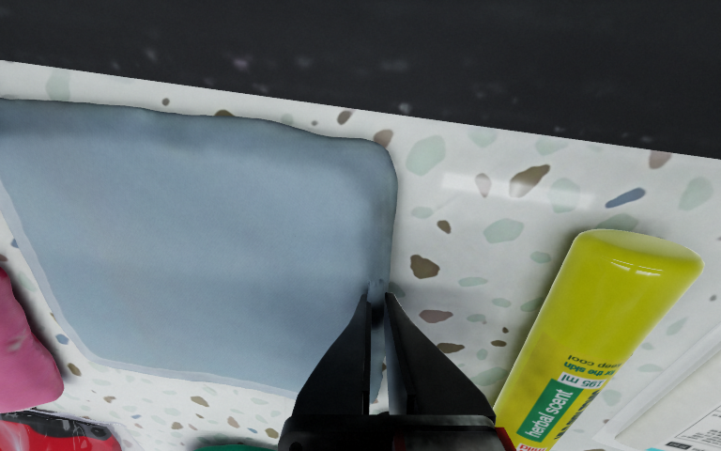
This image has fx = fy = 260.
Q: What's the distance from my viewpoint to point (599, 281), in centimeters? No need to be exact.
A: 11 cm.
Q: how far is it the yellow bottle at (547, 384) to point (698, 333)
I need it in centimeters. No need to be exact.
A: Straight line: 10 cm.
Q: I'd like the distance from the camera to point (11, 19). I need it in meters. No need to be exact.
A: Maybe 0.12 m.
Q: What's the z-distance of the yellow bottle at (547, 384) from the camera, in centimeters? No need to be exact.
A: 14 cm from the camera.
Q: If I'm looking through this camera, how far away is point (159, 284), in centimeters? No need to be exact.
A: I'd say 18 cm.
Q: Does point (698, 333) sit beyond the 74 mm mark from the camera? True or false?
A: True.
